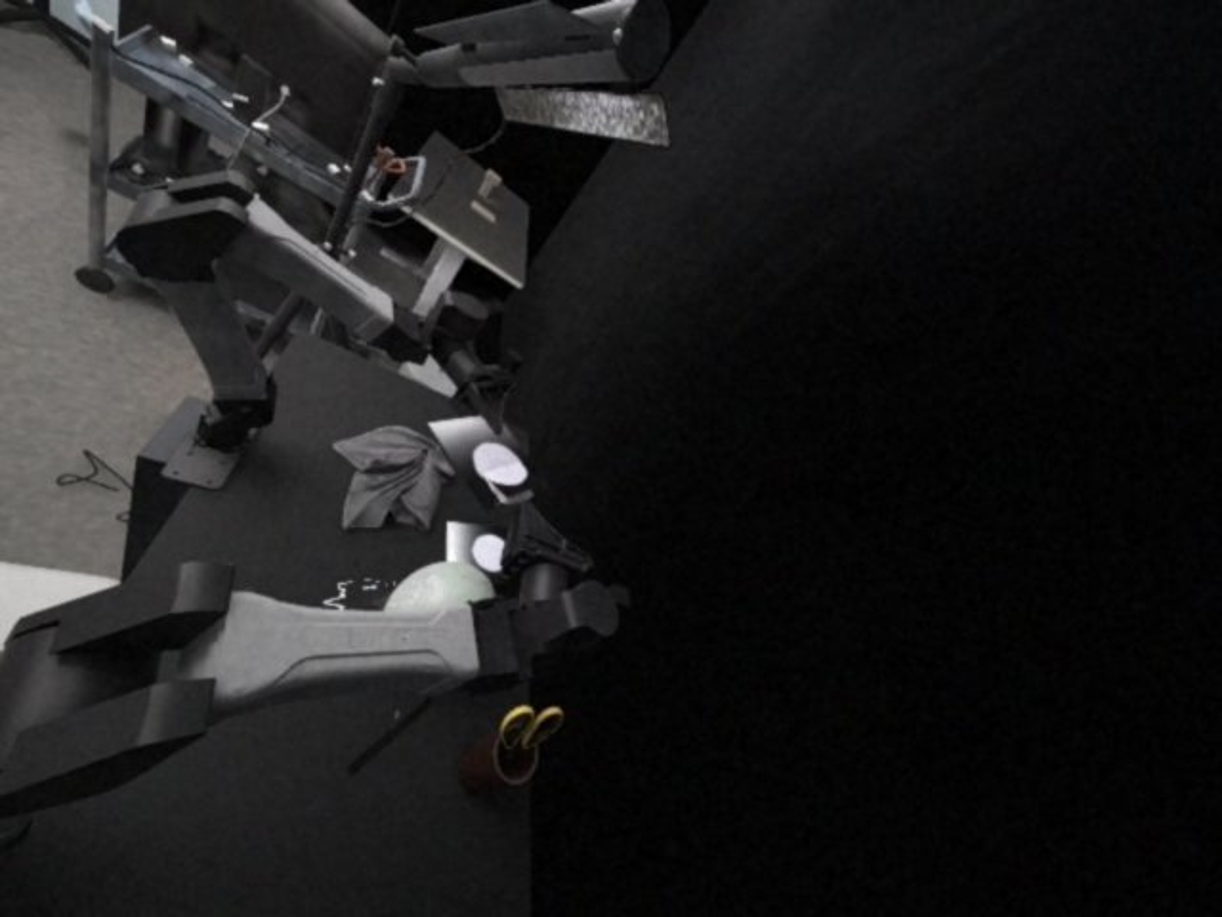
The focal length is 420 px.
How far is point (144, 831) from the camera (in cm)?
43.7
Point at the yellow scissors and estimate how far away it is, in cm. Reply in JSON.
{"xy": [547, 732], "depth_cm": 64.0}
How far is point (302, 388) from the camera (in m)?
0.858
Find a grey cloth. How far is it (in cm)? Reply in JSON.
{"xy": [415, 474], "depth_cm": 89.7}
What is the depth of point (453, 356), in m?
0.667
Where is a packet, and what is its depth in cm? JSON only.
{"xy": [474, 438], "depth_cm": 59.8}
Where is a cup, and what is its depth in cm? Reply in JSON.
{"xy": [480, 757], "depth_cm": 61.9}
